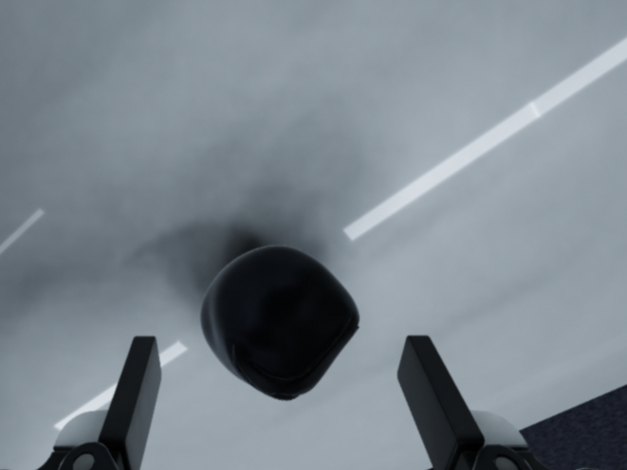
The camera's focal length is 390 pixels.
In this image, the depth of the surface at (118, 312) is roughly 17.3 cm.
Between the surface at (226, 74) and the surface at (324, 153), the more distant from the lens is the surface at (324, 153).
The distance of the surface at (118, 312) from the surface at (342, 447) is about 15.6 cm.
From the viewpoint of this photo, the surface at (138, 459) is 10.9 cm away.
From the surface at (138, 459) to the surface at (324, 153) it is 11.7 cm.
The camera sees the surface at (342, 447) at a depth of 24.5 cm.
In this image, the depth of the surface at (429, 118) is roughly 14.9 cm.
